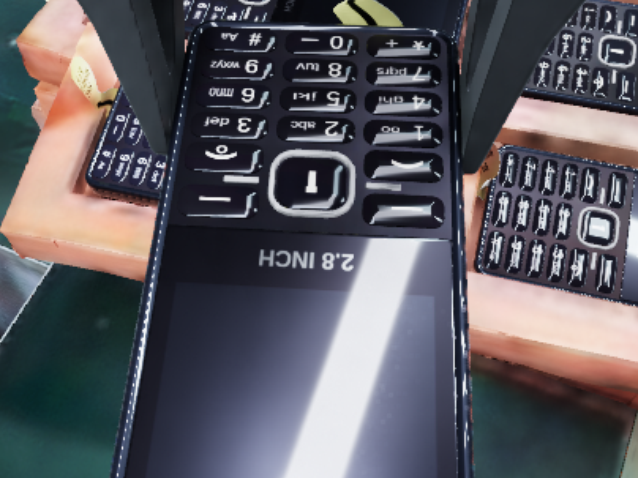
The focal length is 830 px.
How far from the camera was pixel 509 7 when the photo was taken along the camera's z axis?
0.125 m

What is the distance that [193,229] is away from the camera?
144mm

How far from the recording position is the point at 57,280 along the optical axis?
1.386ft

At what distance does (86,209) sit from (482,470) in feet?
0.689

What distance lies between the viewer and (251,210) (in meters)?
0.146

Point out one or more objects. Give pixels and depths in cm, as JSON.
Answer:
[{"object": "phone", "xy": [258, 398], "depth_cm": 12.9}]

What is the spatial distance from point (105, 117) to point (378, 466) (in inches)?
9.38

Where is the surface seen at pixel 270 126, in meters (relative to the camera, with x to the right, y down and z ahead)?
(-0.009, -0.021, 0.156)

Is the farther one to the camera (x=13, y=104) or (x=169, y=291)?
(x=13, y=104)

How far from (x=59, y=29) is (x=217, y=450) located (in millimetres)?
298

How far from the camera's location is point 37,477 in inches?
14.59

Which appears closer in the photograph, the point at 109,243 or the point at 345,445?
the point at 345,445

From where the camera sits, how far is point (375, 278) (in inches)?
5.51

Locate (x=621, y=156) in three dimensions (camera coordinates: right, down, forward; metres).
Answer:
(0.113, -0.031, 0.315)

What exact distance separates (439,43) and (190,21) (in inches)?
7.78

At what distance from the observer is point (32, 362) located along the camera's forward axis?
0.399m

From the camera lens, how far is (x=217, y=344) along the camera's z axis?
0.133 metres

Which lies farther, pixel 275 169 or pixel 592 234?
pixel 592 234
